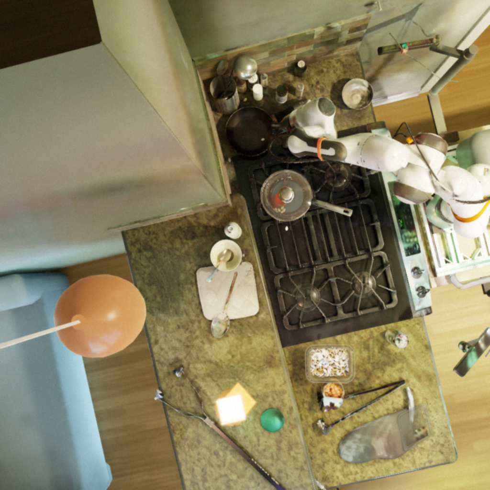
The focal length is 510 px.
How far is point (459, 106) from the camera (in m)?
2.950
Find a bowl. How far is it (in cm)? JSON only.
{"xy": [222, 245], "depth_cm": 187.9}
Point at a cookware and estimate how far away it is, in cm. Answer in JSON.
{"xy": [288, 187], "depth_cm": 189.3}
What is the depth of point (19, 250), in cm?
184.3
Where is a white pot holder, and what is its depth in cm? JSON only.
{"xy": [223, 280], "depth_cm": 189.1}
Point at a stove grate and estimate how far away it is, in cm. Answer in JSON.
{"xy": [264, 236], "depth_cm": 203.9}
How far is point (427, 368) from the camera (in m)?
2.019
